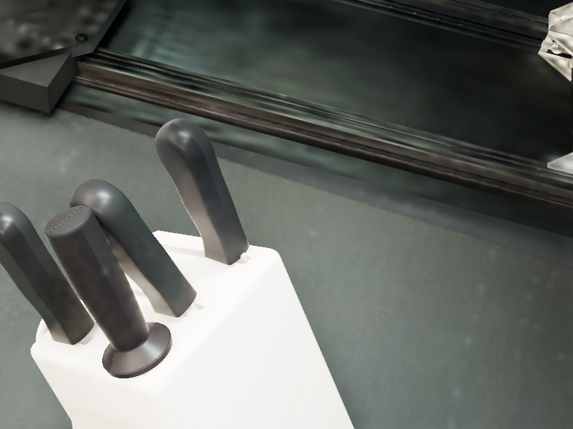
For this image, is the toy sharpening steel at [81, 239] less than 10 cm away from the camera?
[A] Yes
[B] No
[B] No

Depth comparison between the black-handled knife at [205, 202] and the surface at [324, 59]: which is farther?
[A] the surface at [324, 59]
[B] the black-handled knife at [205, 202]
[A] the surface at [324, 59]

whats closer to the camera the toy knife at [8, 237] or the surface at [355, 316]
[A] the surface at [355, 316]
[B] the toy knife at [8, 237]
[B] the toy knife at [8, 237]

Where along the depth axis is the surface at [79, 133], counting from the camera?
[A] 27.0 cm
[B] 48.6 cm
[B] 48.6 cm

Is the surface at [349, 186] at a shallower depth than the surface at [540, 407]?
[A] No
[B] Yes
[A] No

